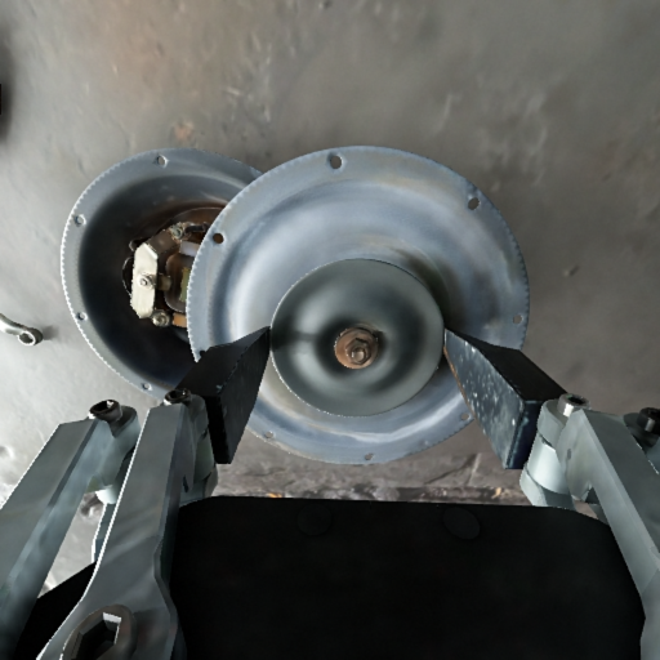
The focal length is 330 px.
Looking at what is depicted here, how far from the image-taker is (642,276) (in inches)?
7.74

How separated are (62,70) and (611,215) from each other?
0.298 metres

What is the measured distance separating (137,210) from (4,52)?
97mm

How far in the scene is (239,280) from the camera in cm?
13.0

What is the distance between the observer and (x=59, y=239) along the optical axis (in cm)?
19.1

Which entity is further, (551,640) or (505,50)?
(505,50)

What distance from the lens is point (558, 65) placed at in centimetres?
15.8

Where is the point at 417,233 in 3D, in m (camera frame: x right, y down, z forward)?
(0.032, -0.035, 0.119)

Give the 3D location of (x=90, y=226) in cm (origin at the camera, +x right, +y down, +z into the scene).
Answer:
(-11.4, -5.0, 15.6)

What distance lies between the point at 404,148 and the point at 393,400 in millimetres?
130

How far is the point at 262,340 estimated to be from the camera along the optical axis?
116mm

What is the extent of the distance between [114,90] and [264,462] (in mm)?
249

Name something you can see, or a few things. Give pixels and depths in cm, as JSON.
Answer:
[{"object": "long silver ring spanner", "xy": [9, 328], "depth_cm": 20.1}]

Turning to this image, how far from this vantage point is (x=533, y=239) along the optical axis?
0.620 ft

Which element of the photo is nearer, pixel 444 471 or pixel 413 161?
pixel 413 161

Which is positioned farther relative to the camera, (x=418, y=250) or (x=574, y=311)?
(x=574, y=311)

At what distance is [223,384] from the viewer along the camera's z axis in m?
0.079

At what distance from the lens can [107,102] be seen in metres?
0.165
